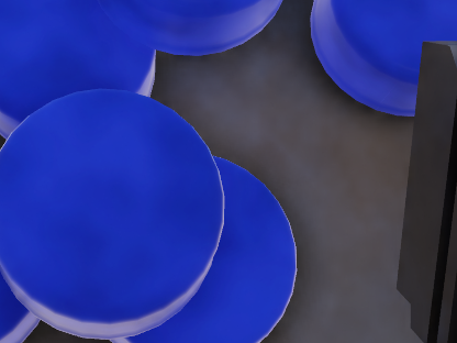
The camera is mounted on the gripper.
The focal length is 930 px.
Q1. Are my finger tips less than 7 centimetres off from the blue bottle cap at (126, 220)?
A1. Yes

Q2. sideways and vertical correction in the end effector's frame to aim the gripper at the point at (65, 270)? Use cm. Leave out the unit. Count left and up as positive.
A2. 0.5, -2.3

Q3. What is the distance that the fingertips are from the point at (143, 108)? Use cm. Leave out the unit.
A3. 3.5

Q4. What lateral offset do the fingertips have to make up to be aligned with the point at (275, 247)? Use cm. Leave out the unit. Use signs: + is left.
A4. -2.2

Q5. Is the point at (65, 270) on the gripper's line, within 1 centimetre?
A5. No

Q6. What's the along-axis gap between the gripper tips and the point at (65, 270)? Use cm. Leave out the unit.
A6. 2.0

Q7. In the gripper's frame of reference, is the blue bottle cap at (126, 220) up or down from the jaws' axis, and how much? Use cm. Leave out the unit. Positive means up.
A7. -1.9

